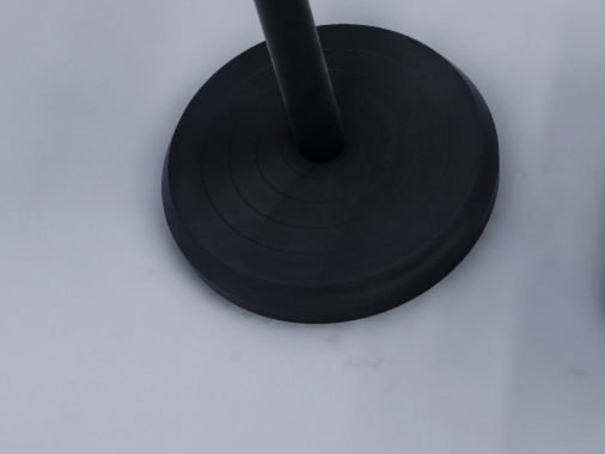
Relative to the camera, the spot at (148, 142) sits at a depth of 710 mm.
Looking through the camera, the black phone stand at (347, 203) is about 657 mm away.
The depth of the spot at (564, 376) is 631 mm.
